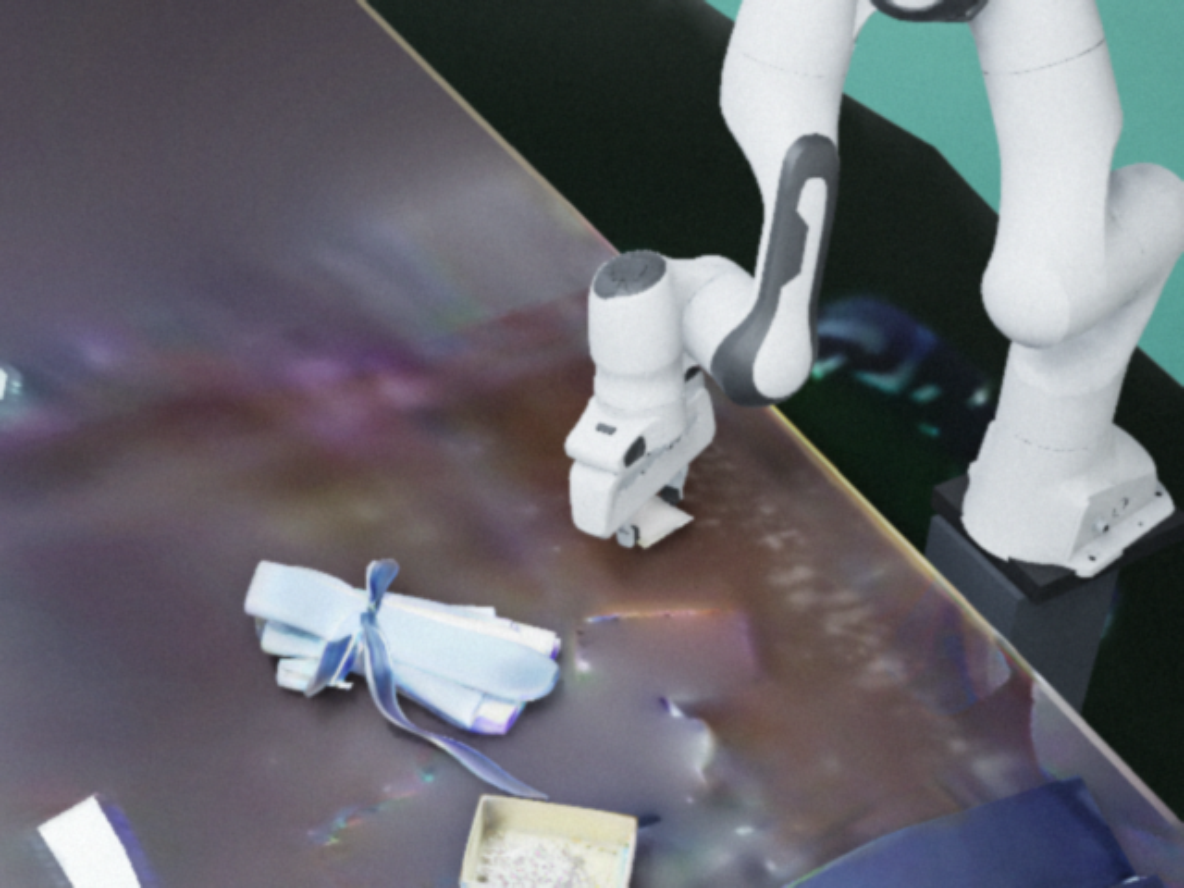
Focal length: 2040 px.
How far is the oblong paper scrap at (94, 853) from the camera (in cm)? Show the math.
Actual size ≈ 5.1 cm
Edge pixels: (64, 871), (118, 840)
Size in pixels = √((118 - 64)² + (871 - 840)²) = 62 px
Depth = focal length × actual size / size in pixels = 2040 × 5.1 / 62 = 167.8 cm
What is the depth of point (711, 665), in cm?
195.5
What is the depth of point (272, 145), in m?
2.64
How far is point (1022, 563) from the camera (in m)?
2.04
